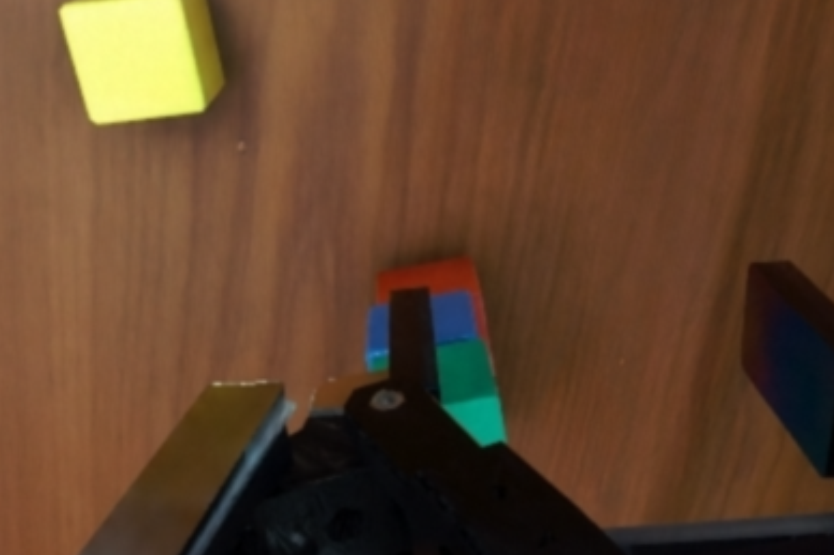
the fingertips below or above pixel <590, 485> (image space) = above
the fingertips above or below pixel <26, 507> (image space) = above
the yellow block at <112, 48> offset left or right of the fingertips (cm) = left: 10.1
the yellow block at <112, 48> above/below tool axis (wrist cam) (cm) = up: 3.7
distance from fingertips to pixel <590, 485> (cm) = 15.8
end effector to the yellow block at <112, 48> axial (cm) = 7.5
